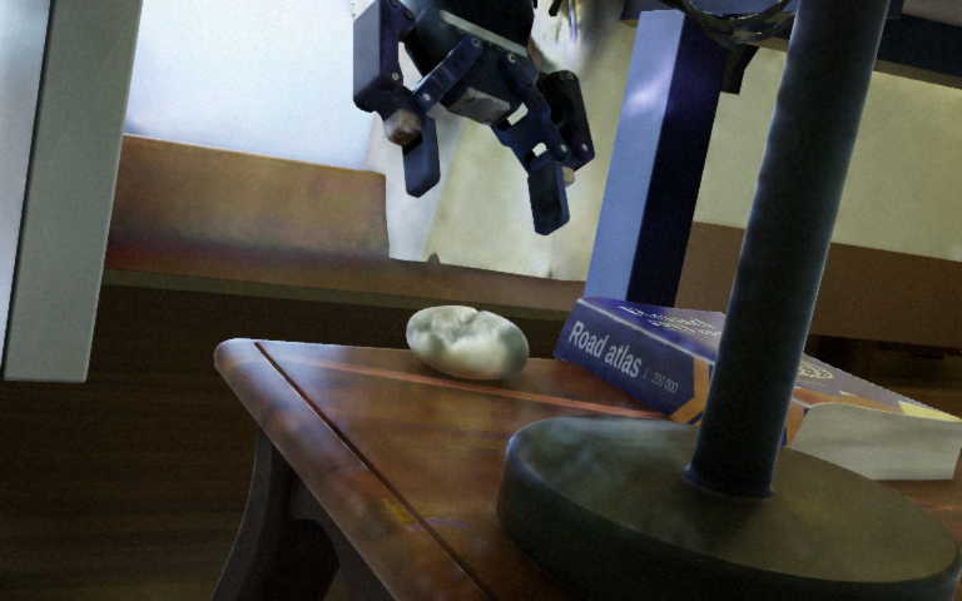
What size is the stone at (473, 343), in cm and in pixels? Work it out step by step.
True span: about 6.0 cm
Edge pixels: (406, 332), (528, 352)
Span in pixels = sqrt((528 - 406)^2 + (352 - 332)^2) = 124 px
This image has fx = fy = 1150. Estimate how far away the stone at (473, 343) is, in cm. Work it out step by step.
Depth = focal length * true span / span in pixels = 1150 * 6.0 / 124 = 55.6 cm
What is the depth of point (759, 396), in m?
0.36
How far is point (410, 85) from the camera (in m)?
1.21
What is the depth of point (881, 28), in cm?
34.2
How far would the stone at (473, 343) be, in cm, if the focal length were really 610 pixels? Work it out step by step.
Depth = focal length * true span / span in pixels = 610 * 6.0 / 124 = 29.5 cm
